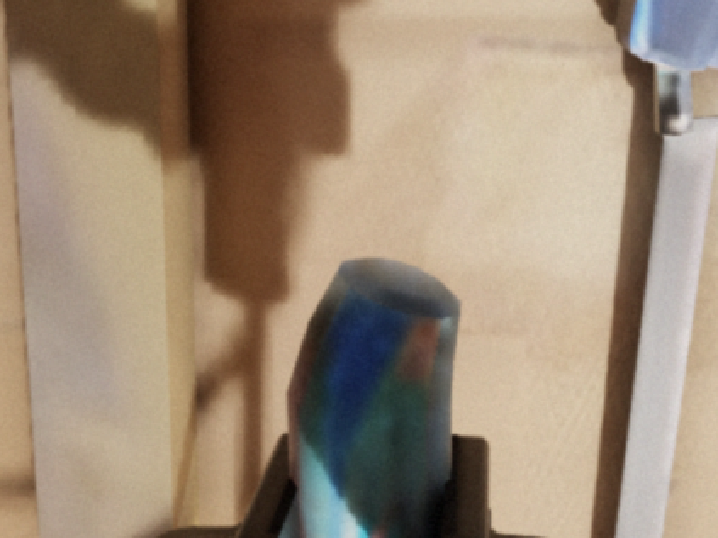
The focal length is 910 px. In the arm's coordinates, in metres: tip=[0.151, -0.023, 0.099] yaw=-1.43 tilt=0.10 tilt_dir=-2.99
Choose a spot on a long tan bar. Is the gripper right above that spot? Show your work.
Long tan bar: at (131, 316)
Spot straight below the gripper: (411, 322)
Gap right in the image: about -0.063 m
Gap up in the image: about 0.007 m
Image right, in the arm's axes = (cos(yaw), sin(yaw)) = (cos(-1.43), sin(-1.43)) = (0.140, -0.990)
Image up, in the arm's axes = (-sin(yaw), cos(yaw)) = (0.990, 0.140)
Move = gap right * image right + gap up * image up = -0.063 * (0.140, -0.990) + 0.007 * (0.990, 0.140) = (-0.002, 0.063) m
New position = tip + move = (0.151, -0.023) + (-0.002, 0.063) = (0.149, 0.040) m
Length of the move = sqrt((-0.002)^2 + 0.063^2) = 0.063 m
Lined up (within 0.02 m)? 0.063 >= 0.02, so no
